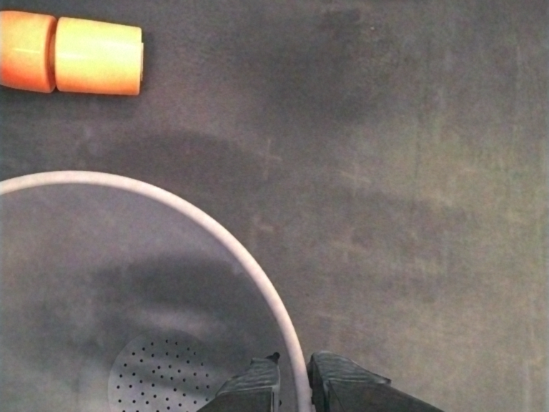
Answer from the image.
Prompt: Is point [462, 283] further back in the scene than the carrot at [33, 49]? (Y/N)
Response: Y.

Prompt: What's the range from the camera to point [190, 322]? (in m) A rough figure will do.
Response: 0.24 m.

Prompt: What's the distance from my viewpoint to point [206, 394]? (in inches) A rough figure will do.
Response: 9 in.

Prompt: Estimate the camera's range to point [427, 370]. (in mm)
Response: 300 mm.

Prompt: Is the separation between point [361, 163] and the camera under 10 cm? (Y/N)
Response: N.

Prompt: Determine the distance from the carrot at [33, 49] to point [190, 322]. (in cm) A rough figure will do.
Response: 15 cm.

